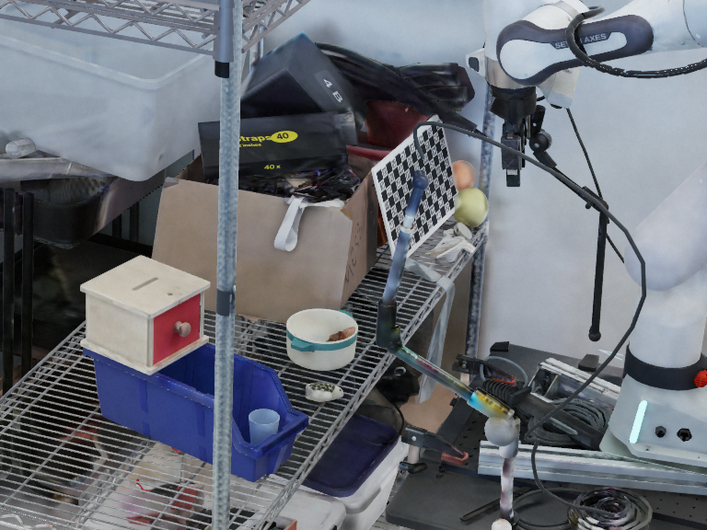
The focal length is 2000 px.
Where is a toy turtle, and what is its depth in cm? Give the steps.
Pixel: (325, 389)
Edge pixels: (305, 392), (343, 392)
Apparent span = 343 - 305 = 38 px
Physical span ≈ 6.4 cm
Distance = focal length × physical span / apparent span = 2000 × 6.4 / 38 = 336.8 cm
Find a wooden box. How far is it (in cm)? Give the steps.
Pixel: (120, 305)
Edge pixels: (80, 289), (208, 339)
Apparent span = √((208 - 80)² + (339 - 289)²) = 137 px
Physical span ≈ 22.9 cm
Distance = focal length × physical span / apparent span = 2000 × 22.9 / 137 = 334.3 cm
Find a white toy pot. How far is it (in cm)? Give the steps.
Pixel: (334, 356)
Edge pixels: (286, 339), (356, 339)
Apparent span = 356 - 286 = 70 px
Physical span ≈ 12.1 cm
Distance = focal length × physical span / apparent span = 2000 × 12.1 / 70 = 345.7 cm
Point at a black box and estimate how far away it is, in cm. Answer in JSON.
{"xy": [295, 142], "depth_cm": 369.7}
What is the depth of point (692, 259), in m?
2.90
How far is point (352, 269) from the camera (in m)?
3.70
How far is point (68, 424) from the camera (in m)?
4.28
